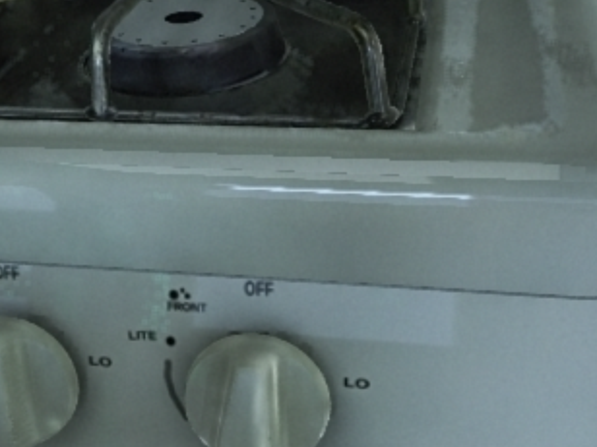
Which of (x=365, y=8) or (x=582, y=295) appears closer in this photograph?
(x=582, y=295)

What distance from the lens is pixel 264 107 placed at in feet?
1.348

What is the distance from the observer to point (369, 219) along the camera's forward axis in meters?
0.296

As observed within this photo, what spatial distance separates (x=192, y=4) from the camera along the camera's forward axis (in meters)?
0.455

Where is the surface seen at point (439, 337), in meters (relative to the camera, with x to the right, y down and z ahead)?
(0.045, 0.037, 0.307)

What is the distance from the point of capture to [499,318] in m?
0.302

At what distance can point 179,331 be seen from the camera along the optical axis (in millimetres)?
320

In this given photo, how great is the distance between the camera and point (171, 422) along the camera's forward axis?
33.2 cm

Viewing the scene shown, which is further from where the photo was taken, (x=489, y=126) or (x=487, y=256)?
(x=489, y=126)

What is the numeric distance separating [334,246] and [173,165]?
2.25 inches

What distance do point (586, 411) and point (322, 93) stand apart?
0.185 metres

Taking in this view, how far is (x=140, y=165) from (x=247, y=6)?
16.9 centimetres

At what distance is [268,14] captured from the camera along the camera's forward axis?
440 mm

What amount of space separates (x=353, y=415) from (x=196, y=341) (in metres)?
0.059

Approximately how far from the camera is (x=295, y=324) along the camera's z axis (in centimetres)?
31.3

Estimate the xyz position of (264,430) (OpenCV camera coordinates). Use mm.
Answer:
(-11, 65, 295)

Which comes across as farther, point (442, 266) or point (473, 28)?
point (473, 28)
